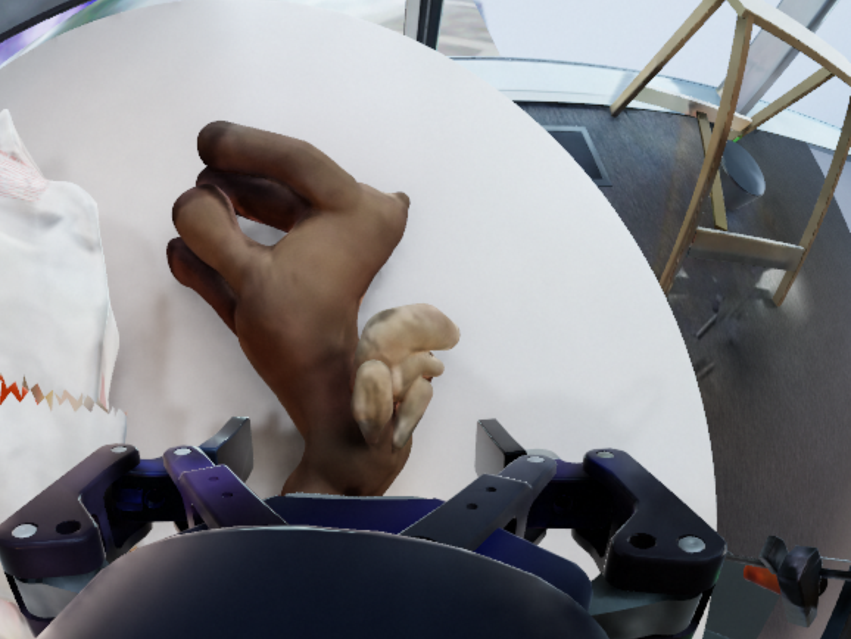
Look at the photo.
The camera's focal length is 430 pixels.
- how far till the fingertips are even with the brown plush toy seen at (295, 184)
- approx. 33 mm
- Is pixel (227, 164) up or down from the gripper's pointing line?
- up
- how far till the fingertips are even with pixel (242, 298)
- approx. 14 mm
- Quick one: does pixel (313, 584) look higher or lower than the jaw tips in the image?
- lower
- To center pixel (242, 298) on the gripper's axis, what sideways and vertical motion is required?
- 52 mm to the left, 55 mm up
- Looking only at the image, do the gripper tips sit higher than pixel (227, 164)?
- no
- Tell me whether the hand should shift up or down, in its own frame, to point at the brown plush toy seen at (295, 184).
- up
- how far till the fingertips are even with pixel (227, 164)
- approx. 46 mm
